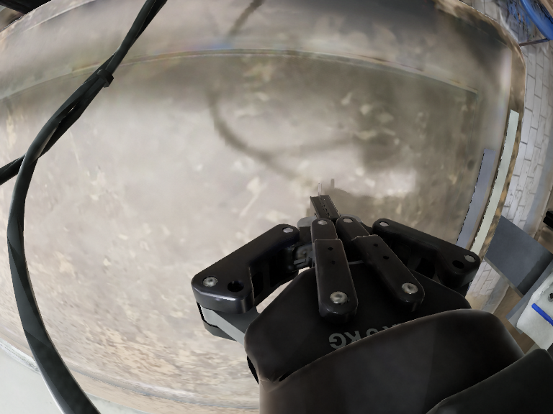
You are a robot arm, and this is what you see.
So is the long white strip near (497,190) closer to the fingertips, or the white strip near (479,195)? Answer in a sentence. The white strip is nearest.
